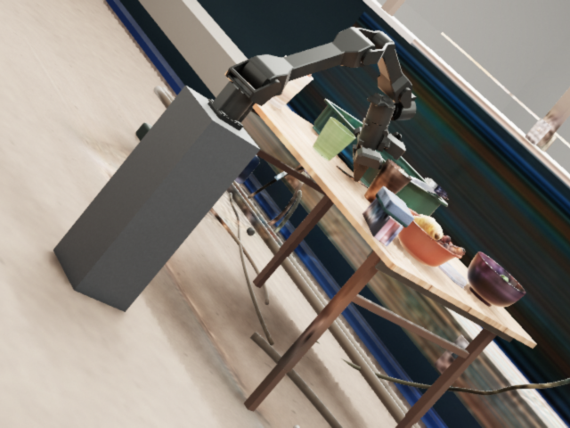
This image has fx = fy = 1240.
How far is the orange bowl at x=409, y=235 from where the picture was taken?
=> approximately 2.65 m
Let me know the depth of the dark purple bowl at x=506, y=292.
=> approximately 2.77 m
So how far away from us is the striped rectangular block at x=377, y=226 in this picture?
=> approximately 2.56 m
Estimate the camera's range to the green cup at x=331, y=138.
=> approximately 2.89 m
